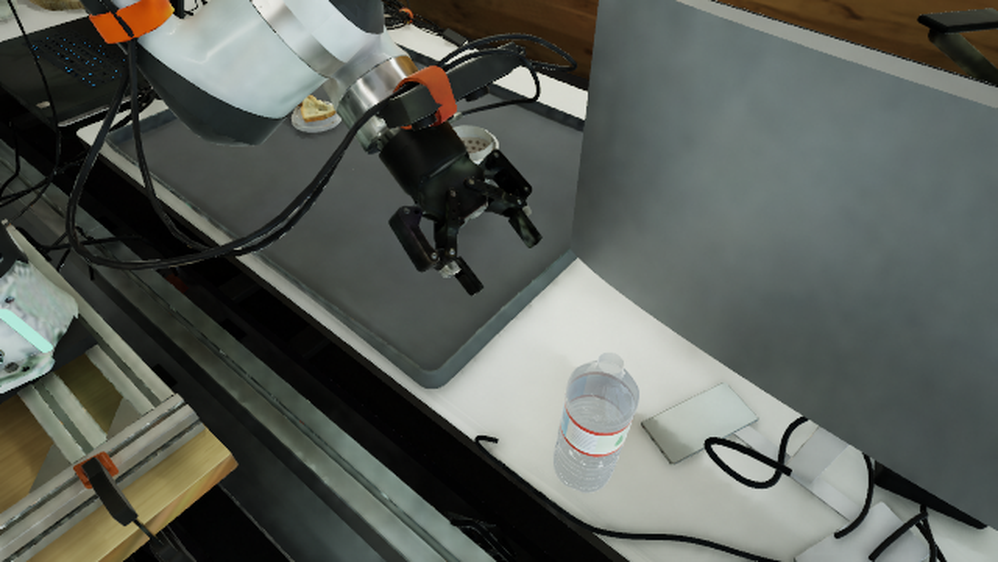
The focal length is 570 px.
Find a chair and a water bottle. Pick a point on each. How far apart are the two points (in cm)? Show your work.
Chair: pixel (981, 71), depth ≈ 149.2 cm
Water bottle: pixel (605, 392), depth ≈ 48.5 cm
Difference across the image ≈ 134.2 cm
Depth difference = 149.2 − 48.5 = 100.7 cm
Total distance = √(difference across the image² + depth difference²) = √(134.2² + 100.7²) = 167.8 cm
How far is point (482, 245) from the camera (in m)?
0.859
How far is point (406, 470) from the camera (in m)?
0.917
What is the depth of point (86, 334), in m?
0.672
